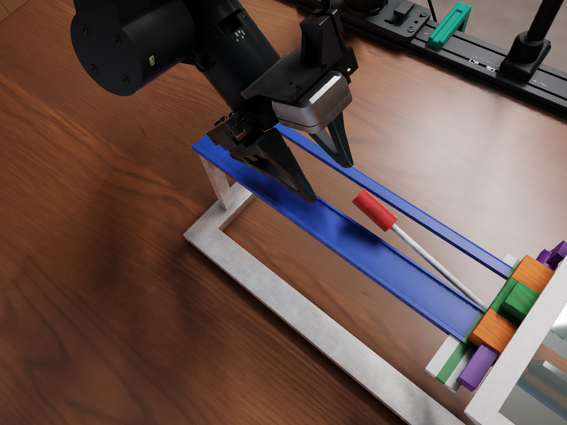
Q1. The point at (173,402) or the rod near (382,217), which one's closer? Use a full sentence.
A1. Of the rod near (382,217) and the point at (173,402), the shallower in depth is the rod near (382,217).

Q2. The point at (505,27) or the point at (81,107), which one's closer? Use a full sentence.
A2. Of the point at (81,107) and the point at (505,27), the shallower in depth is the point at (81,107).

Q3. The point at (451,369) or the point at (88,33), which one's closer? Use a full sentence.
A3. Of the point at (88,33) and the point at (451,369), the shallower in depth is the point at (88,33).

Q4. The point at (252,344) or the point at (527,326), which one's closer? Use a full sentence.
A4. Of the point at (527,326) and the point at (252,344), the shallower in depth is the point at (527,326).

